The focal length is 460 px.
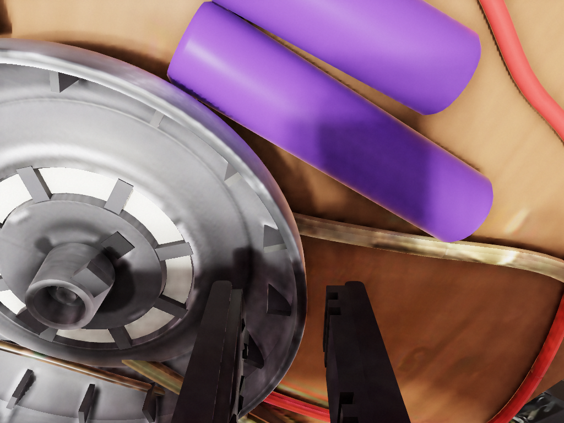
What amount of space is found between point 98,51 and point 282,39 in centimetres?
3.7

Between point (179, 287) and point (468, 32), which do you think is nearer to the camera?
point (468, 32)

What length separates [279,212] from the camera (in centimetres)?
8.2

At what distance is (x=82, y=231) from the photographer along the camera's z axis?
98 mm

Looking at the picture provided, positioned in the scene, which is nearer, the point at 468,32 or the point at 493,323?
the point at 468,32

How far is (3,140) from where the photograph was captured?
0.293ft

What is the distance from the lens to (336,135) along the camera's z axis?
8.3 cm

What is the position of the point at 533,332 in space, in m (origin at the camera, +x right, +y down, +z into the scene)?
(0.070, 0.034, 0.127)

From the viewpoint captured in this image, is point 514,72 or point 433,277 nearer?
point 514,72

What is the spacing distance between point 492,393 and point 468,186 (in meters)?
0.083

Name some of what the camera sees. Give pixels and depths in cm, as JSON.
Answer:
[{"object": "red wire", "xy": [503, 18], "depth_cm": 8.3}, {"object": "beige wire", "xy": [417, 241], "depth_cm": 10.5}]

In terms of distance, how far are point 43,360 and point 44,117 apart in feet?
0.225

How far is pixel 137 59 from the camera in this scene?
9.2 cm

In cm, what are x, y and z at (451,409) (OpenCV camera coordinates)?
(5.3, 6.3, 14.4)

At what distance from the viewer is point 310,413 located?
140 millimetres

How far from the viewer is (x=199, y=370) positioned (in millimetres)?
70

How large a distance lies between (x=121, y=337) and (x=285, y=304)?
44mm

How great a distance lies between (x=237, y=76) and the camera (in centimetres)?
7.8
